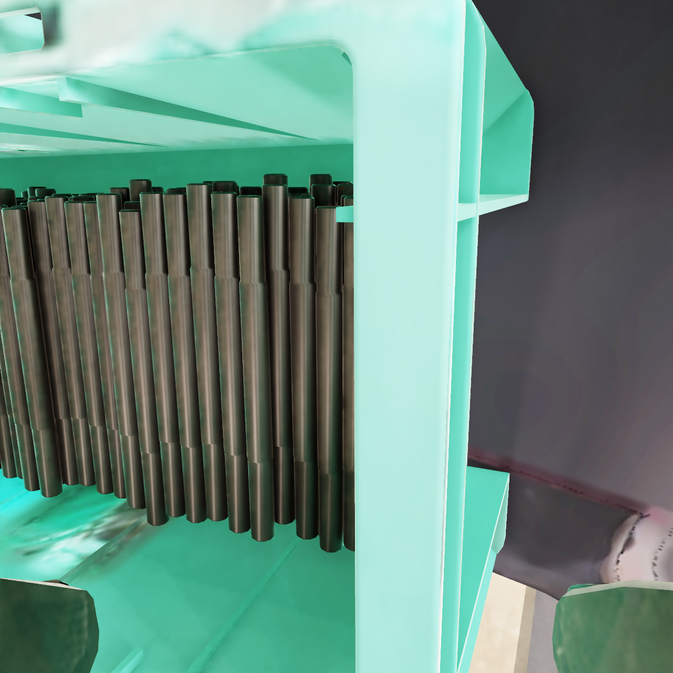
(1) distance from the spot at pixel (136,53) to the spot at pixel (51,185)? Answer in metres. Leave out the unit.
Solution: 0.239
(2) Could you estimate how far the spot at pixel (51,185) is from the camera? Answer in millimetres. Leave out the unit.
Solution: 314
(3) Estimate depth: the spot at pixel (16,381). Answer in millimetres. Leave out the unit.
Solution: 267
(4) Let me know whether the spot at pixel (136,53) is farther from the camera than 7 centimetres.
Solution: yep
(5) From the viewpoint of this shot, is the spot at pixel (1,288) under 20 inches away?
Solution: yep
